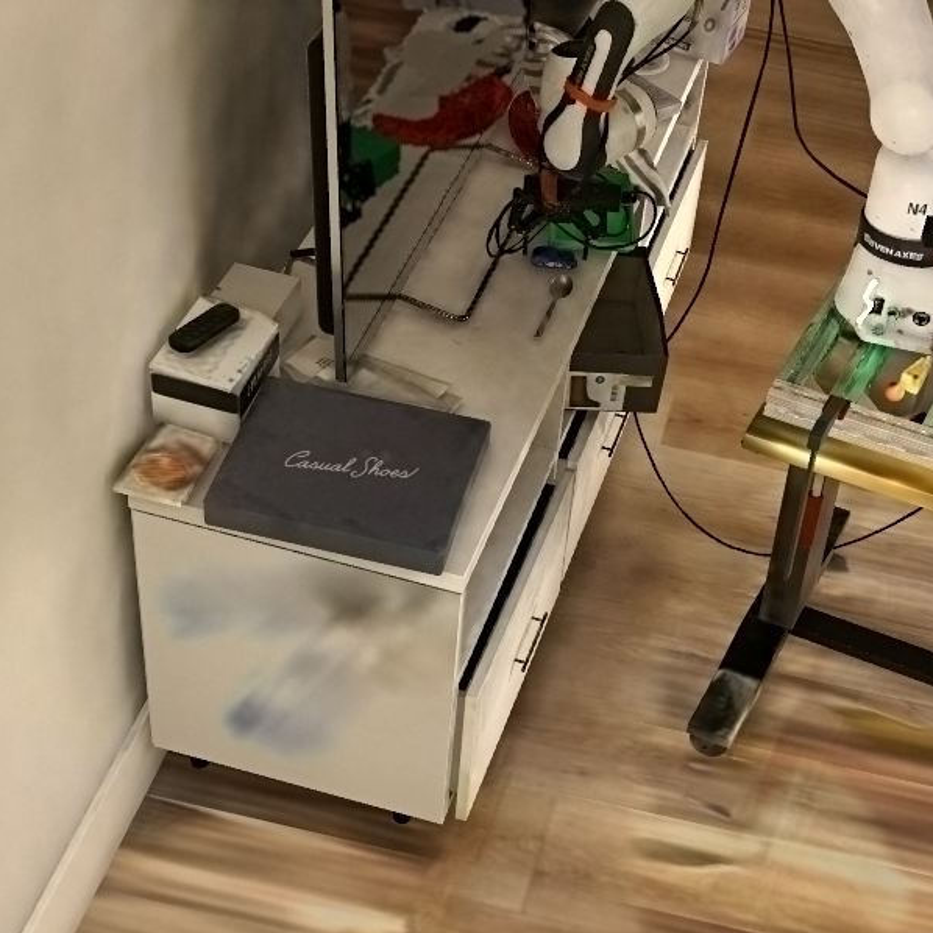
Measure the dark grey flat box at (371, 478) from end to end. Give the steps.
Physical size: about 31.4 cm
Endpoints: (230, 447), (467, 499)
Size in the image = sqrt((467 - 230)^2 + (499 - 447)^2) = 243 px
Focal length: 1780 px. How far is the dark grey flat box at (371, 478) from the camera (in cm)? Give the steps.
Distance = focal length * physical size / size in the image = 1780 * 31.4 / 243 = 230.0 cm
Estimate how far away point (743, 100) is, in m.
4.446
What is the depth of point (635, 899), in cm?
264.6
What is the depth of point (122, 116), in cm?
206.5
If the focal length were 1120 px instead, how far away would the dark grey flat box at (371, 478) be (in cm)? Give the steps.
Distance = focal length * physical size / size in the image = 1120 * 31.4 / 243 = 144.7 cm
